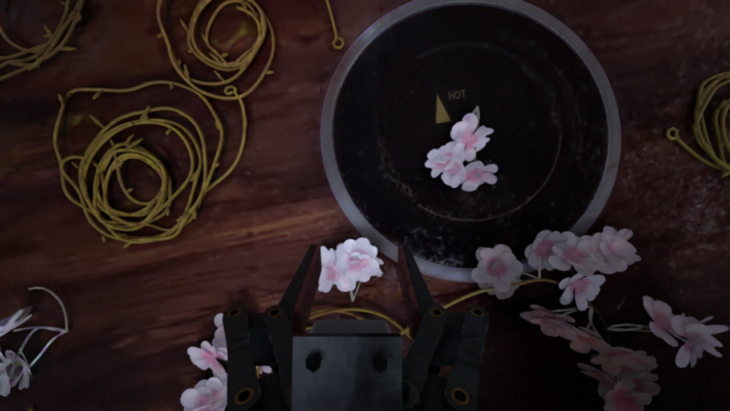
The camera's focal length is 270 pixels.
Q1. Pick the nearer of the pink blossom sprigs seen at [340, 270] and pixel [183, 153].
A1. the pink blossom sprigs seen at [340, 270]

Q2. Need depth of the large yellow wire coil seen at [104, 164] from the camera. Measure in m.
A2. The camera is 0.286 meters from the large yellow wire coil seen at [104, 164].

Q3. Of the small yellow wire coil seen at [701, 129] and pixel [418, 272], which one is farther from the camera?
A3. The small yellow wire coil seen at [701, 129] is more distant.

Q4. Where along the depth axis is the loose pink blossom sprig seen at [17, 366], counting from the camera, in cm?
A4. I'd say 25.9 centimeters.

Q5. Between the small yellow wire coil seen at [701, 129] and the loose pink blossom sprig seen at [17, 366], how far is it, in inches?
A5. Somewhere around 28.0 inches.

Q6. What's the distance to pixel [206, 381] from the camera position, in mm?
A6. 257 millimeters from the camera.

